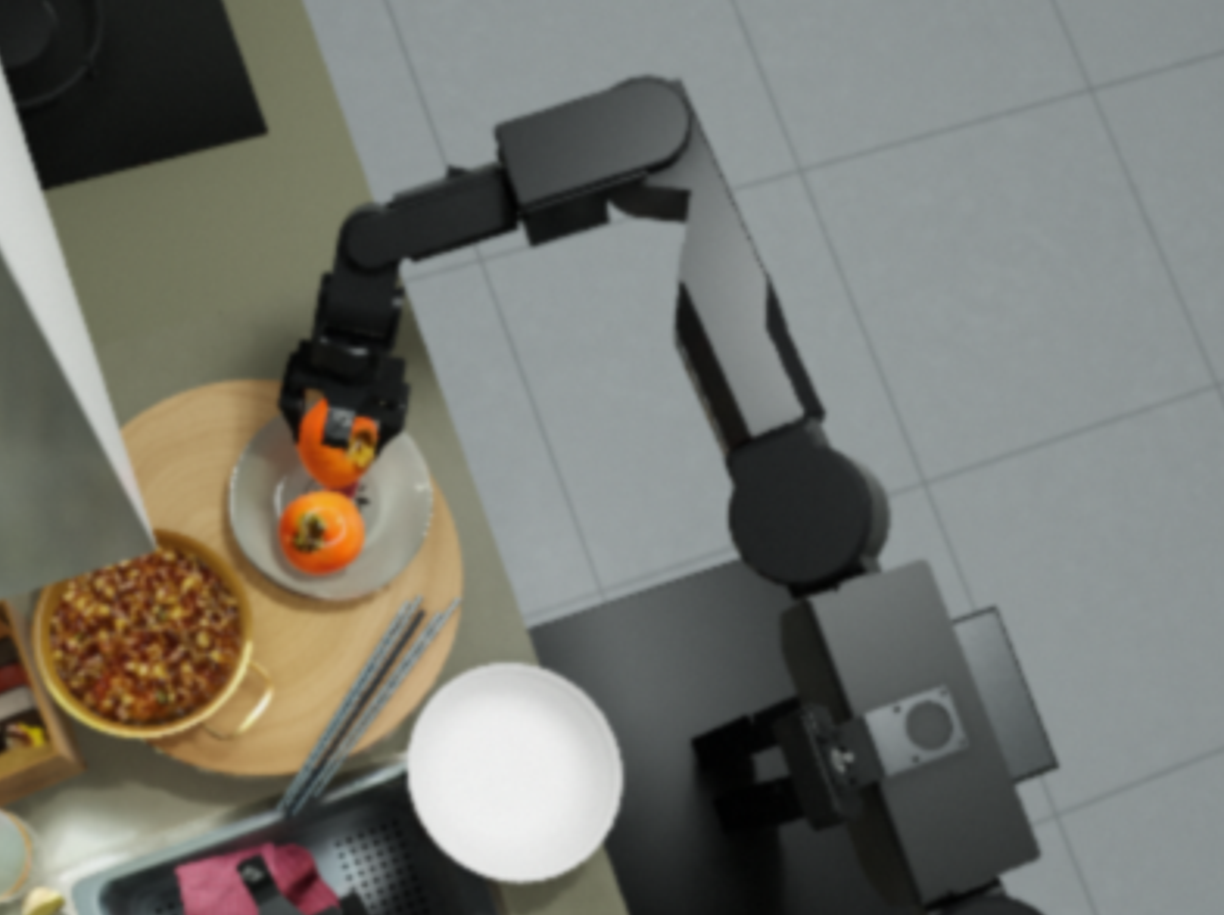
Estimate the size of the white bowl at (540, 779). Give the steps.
Actual size: about 21.3 cm
Edge pixels: (515, 662), (515, 879)
Apparent size = 879 - 662 = 217 px
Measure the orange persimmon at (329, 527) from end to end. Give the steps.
Actual size: about 8.1 cm
Edge pixels: (283, 551), (359, 513)
Apparent size = sqrt((359 - 283)^2 + (551 - 513)^2) = 85 px
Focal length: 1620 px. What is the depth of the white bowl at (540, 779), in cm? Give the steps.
Depth = focal length * actual size / apparent size = 1620 * 21.3 / 217 = 159.0 cm
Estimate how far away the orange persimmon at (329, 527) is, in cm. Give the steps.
Depth = focal length * actual size / apparent size = 1620 * 8.1 / 85 = 154.4 cm
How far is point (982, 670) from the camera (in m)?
1.455
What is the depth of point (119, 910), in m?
1.613
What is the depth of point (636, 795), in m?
2.346
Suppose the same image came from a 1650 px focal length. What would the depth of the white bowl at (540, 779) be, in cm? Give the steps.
Depth = focal length * actual size / apparent size = 1650 * 21.3 / 217 = 162.0 cm
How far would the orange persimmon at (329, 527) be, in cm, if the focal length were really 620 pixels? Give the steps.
Depth = focal length * actual size / apparent size = 620 * 8.1 / 85 = 59.1 cm
